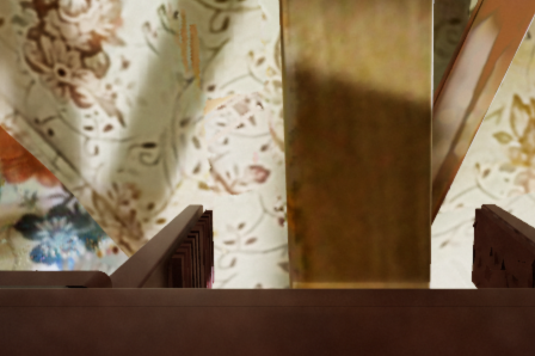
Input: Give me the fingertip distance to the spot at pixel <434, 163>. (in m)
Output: ~0.259m.
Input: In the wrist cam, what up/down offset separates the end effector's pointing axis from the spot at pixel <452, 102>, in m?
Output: Up by 0.026m.
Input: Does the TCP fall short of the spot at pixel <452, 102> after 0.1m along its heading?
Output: Yes.
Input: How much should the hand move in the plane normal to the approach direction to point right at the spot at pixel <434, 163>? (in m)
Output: Right by 0.080m; down by 0.017m.
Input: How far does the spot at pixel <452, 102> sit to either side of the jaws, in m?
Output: Right by 0.091m.
